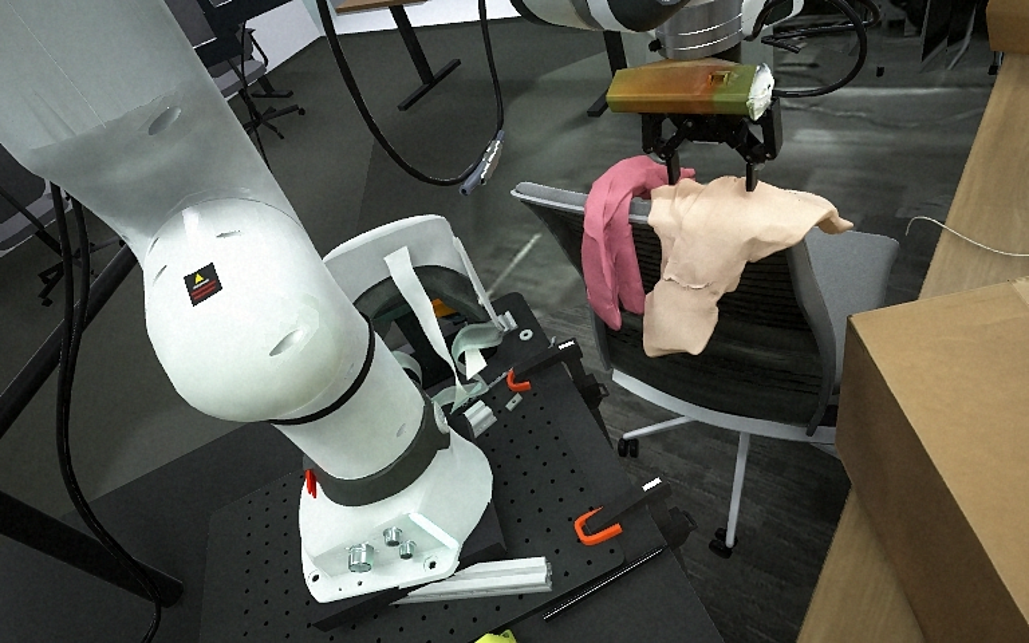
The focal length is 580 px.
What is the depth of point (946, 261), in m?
0.949
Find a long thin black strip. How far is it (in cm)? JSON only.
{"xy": [622, 571], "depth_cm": 55.6}
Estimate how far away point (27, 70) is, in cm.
25.9
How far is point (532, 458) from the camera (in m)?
0.672
